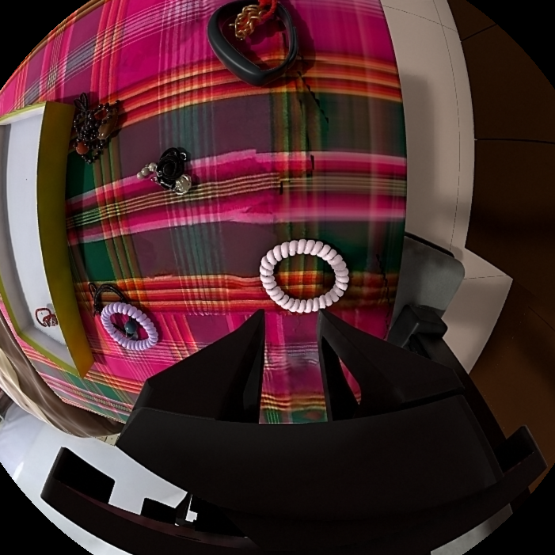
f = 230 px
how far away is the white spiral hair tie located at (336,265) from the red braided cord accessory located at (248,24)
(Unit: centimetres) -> 16.1
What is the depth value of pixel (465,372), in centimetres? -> 36.9
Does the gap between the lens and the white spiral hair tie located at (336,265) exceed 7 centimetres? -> Yes
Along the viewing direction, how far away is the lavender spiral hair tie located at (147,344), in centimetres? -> 18.0
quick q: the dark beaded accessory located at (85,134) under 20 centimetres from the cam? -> Yes
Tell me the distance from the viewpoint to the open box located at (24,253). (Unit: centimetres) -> 14.9
